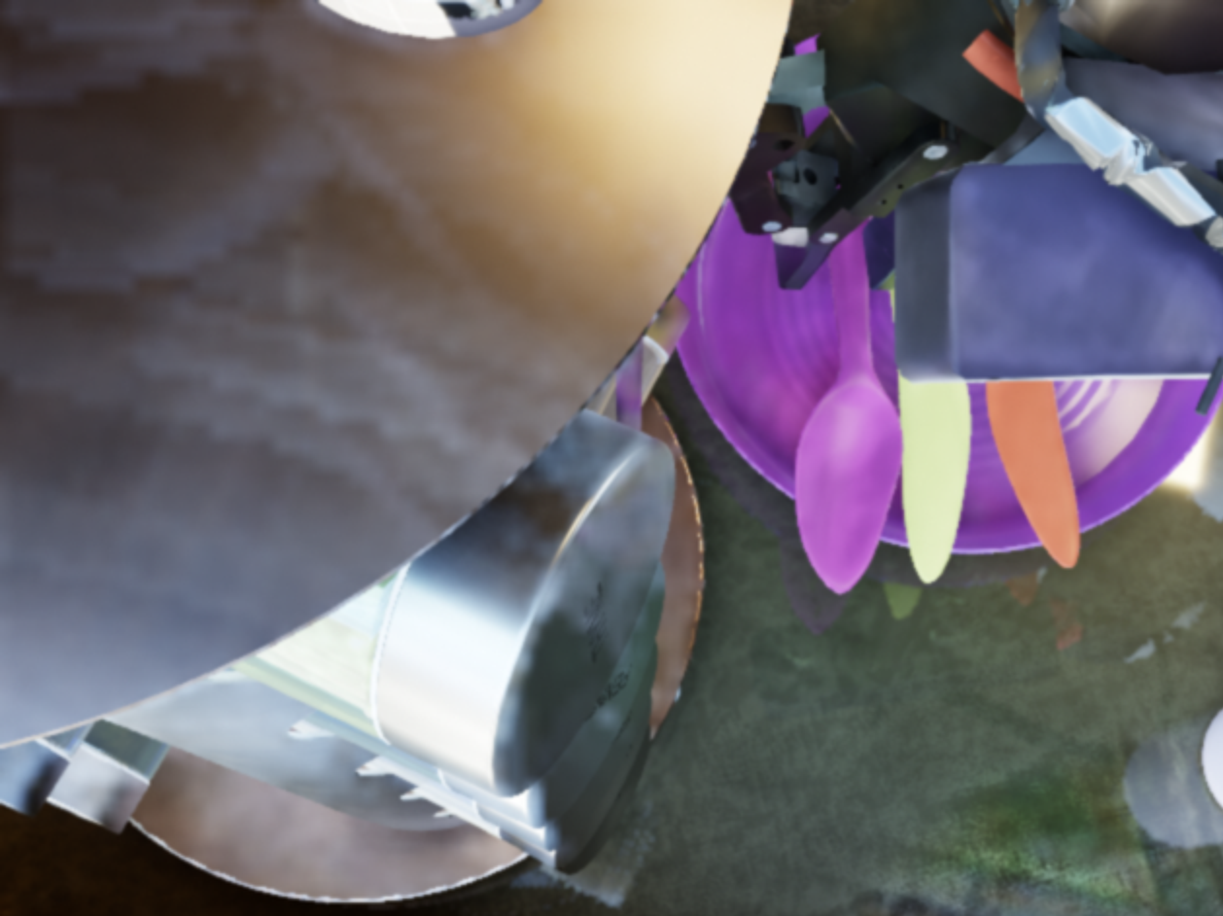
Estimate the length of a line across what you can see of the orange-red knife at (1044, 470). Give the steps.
Real size ~ 1.9 cm
Edges: (1009, 478), (1068, 466)
Size in the image = sqrt((1068 - 1009)**2 + (478 - 466)**2) = 60 px
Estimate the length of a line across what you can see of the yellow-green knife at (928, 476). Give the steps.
Real size ~ 2.0 cm
Edges: (902, 477), (966, 475)
Size in the image = sqrt((966 - 902)**2 + (477 - 475)**2) = 64 px
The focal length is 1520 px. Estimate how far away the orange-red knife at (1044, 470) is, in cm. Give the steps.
Distance from the camera = focal length * real size / size in the image = 1520 * 1.9 / 60 = 48.1 cm
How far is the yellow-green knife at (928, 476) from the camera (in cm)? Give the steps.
Distance from the camera = focal length * real size / size in the image = 1520 * 2.0 / 64 = 47.5 cm
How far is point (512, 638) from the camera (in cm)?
14.8
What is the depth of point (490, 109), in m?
0.14
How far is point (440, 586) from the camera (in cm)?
15.0
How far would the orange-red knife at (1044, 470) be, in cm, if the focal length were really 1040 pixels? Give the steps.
Distance from the camera = focal length * real size / size in the image = 1040 * 1.9 / 60 = 32.9 cm
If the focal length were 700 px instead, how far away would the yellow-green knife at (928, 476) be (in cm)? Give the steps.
Distance from the camera = focal length * real size / size in the image = 700 * 2.0 / 64 = 21.9 cm
